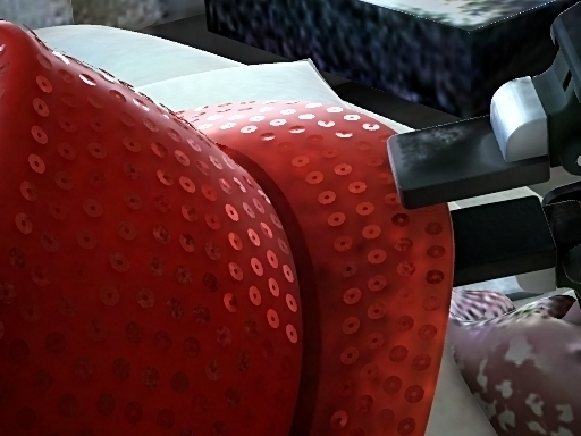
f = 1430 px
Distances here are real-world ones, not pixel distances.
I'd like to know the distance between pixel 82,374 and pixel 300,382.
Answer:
0.07 m
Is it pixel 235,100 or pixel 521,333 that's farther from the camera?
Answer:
Pixel 235,100
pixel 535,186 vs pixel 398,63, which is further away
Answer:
Pixel 535,186
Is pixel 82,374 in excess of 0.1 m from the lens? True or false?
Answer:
True
